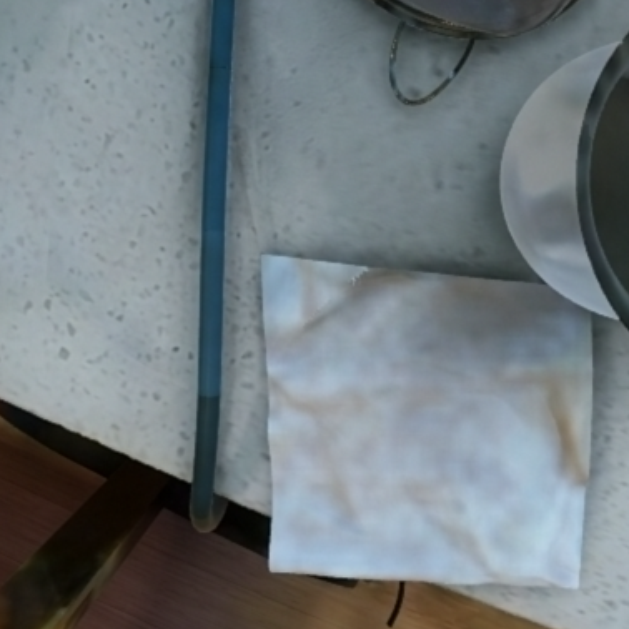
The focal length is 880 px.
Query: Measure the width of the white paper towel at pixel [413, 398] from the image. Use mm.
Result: 119 mm.
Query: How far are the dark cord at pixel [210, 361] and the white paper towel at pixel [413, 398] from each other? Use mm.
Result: 75 mm.
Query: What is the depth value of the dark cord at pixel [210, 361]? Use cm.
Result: 31 cm.
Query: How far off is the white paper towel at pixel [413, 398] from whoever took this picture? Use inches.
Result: 12 in.
